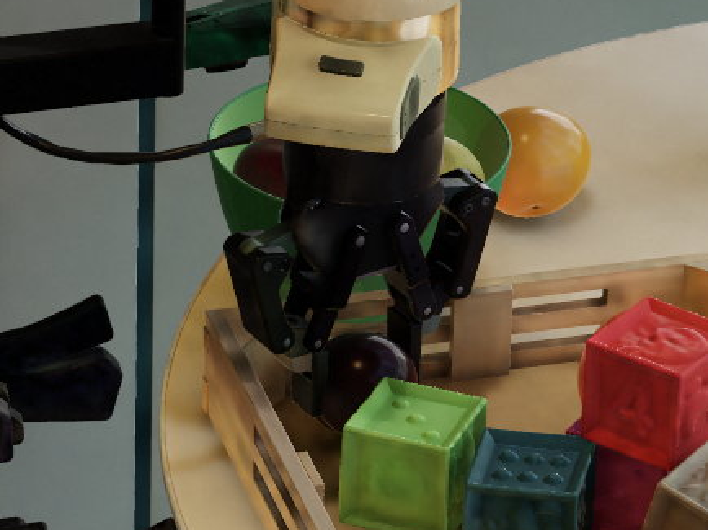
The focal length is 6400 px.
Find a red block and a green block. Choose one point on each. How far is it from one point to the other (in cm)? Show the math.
Red block: pixel (658, 408), depth: about 299.6 cm
Green block: pixel (395, 436), depth: about 301.0 cm
Offset in the image plane: about 12.5 cm
Depth offset = 301.0 - 299.6 = 1.4 cm
Straight-line distance = sqrt(offset in the image plane^2 + depth offset^2) = sqrt(12.5^2 + 1.4^2) = 12.6 cm
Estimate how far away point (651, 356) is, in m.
3.00
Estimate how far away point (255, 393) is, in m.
3.05
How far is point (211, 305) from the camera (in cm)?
322.5
